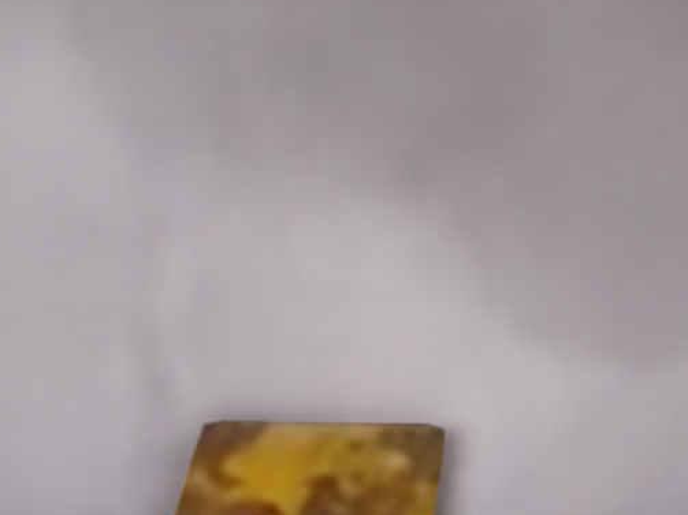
Measured from the camera, the spot at (219,12) is 12.0 centimetres away.
Comparing the spot at (534,447) and the spot at (229,190), the smaller distance from the camera belongs to the spot at (229,190).
The straight-line distance between the spot at (378,485) and the spot at (534,447) is 2.7 centimetres.
Relative to the camera, the spot at (438,514) sits at a depth of 14.6 centimetres.
The camera's distance to the spot at (378,485) comes out to 13.9 centimetres.
Of the spot at (302,104) and the spot at (627,399), the lower depth value goes to the spot at (302,104).
The distance of the spot at (627,399) from the spot at (438,514) is about 3.7 centimetres.
